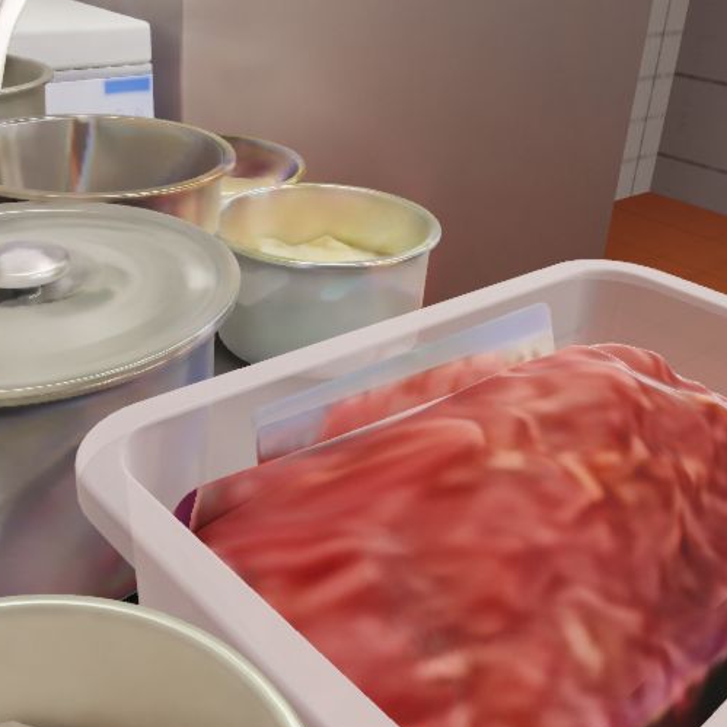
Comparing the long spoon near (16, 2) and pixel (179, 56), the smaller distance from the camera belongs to the long spoon near (16, 2).
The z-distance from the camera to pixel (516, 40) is 1725 mm.
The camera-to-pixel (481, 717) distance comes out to 208 mm.
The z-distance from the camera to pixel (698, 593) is 230 mm.
